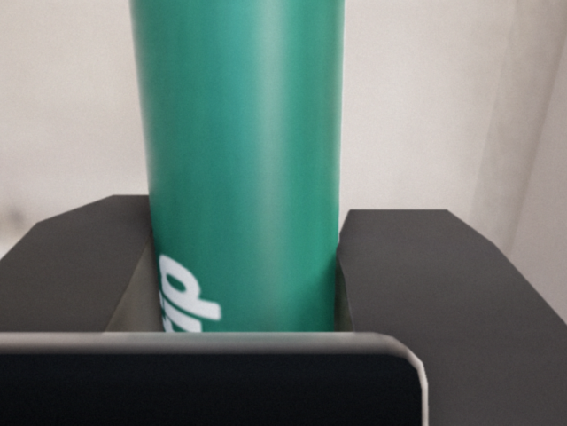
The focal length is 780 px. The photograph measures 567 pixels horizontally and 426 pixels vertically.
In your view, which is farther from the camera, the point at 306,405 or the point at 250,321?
the point at 250,321

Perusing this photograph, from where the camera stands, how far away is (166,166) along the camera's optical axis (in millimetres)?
64

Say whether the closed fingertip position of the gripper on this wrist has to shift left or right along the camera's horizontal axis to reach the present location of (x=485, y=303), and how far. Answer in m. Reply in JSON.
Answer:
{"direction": "right", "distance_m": 0.019}

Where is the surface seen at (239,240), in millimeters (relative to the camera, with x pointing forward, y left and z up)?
(65, 4, -2)

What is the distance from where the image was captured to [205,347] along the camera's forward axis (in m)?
0.019

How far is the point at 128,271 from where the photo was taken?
2.56 inches

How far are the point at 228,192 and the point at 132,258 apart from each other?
0.011 meters

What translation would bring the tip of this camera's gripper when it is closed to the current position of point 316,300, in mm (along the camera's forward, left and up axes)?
(-13, -6, 1)

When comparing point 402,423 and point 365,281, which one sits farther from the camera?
point 365,281

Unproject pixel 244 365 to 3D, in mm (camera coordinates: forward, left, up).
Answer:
(19, 1, -4)

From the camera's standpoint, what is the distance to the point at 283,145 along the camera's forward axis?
6.1 centimetres

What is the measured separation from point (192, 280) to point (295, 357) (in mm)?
50

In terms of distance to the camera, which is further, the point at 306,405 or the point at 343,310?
the point at 343,310

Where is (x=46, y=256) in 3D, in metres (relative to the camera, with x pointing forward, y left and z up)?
(0.067, 0.020, -0.004)

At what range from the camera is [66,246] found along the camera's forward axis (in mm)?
69

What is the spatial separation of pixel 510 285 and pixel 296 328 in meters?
0.019

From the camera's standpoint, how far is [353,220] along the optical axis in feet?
0.253

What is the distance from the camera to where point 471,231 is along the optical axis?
0.246 ft

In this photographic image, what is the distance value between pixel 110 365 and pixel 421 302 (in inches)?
1.81

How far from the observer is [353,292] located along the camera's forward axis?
0.064m

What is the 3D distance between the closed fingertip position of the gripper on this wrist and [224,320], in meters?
0.016

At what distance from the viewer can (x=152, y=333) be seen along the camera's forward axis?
0.022 m
